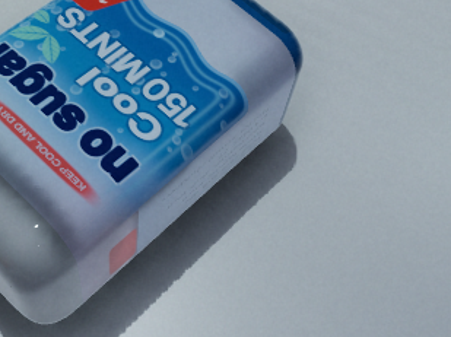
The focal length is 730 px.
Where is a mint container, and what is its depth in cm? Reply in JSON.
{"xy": [162, 72], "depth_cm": 17.2}
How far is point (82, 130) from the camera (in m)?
0.162
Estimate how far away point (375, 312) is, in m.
0.190
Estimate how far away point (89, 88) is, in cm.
16.8
